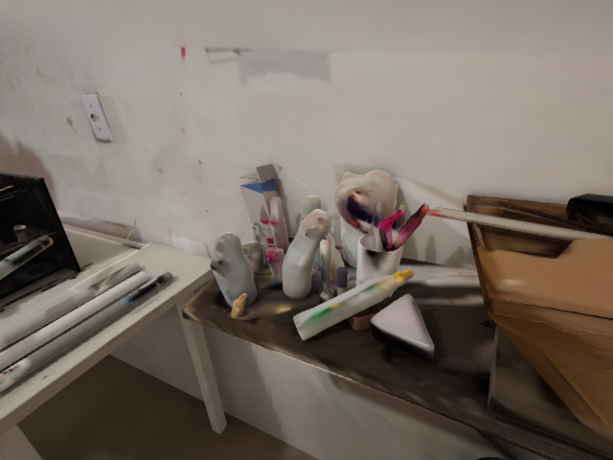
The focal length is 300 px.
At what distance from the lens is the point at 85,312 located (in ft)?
2.051

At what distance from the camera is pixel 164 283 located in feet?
2.359

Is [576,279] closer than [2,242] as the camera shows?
Yes

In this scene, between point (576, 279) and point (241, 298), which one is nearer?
point (576, 279)

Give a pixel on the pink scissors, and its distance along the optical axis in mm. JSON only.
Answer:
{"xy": [384, 230], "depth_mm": 426}

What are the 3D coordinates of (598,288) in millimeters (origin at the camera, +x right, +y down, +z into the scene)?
(233, 47, 239)

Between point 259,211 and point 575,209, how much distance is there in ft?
1.629

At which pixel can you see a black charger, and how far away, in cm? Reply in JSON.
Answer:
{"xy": [590, 213], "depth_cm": 37.1}

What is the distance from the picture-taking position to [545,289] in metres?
0.243

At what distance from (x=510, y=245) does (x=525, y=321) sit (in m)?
0.135

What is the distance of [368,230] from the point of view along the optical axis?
0.495 m

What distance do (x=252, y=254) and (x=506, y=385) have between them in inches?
15.65

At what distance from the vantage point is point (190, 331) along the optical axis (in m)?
0.913

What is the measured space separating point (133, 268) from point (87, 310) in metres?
0.163

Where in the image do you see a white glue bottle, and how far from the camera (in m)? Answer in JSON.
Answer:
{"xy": [324, 311], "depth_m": 0.388}

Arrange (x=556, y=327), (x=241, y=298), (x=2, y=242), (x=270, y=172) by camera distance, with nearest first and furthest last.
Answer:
1. (x=556, y=327)
2. (x=241, y=298)
3. (x=270, y=172)
4. (x=2, y=242)

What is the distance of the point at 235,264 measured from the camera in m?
0.446

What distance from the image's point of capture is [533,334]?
0.243 metres

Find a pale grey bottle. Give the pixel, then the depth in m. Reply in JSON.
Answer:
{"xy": [226, 259], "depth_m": 0.444}

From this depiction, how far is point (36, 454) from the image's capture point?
1.888 feet

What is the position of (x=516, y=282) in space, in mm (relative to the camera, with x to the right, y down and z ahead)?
(179, 44, 255)
